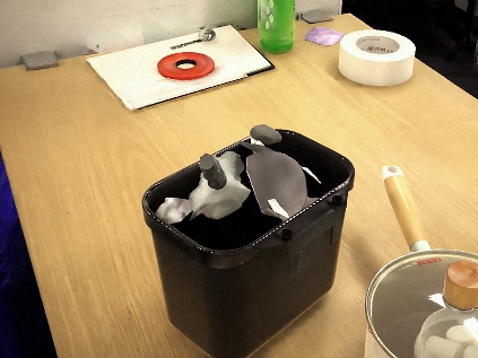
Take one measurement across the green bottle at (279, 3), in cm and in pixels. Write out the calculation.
Actual size ≈ 6.1 cm
Edge pixels: (261, 3), (294, 3)
Size in pixels = 294 - 261 = 33 px
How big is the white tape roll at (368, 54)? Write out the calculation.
Actual size ≈ 13.1 cm
Edge pixels: (339, 54), (413, 61)
Size in pixels = sqrt((413 - 339)^2 + (61 - 54)^2) = 74 px
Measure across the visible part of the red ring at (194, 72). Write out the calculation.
Actual size ≈ 9.8 cm
Edge pixels: (157, 66), (214, 66)
Size in pixels = 214 - 157 = 57 px
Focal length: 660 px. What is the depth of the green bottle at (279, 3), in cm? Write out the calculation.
Depth = focal length * actual size / size in pixels = 660 * 6.1 / 33 = 122.0 cm
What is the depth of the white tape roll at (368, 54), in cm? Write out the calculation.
Depth = focal length * actual size / size in pixels = 660 * 13.1 / 74 = 116.8 cm
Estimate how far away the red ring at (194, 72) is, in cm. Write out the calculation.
Depth = focal length * actual size / size in pixels = 660 * 9.8 / 57 = 113.5 cm
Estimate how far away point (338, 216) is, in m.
0.59
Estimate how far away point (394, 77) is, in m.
1.14
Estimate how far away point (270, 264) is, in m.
0.58
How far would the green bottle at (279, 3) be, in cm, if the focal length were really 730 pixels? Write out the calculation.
Depth = focal length * actual size / size in pixels = 730 * 6.1 / 33 = 134.9 cm
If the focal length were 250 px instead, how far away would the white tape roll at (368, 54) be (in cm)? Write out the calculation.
Depth = focal length * actual size / size in pixels = 250 * 13.1 / 74 = 44.3 cm
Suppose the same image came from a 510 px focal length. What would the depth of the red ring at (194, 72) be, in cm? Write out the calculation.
Depth = focal length * actual size / size in pixels = 510 * 9.8 / 57 = 87.7 cm
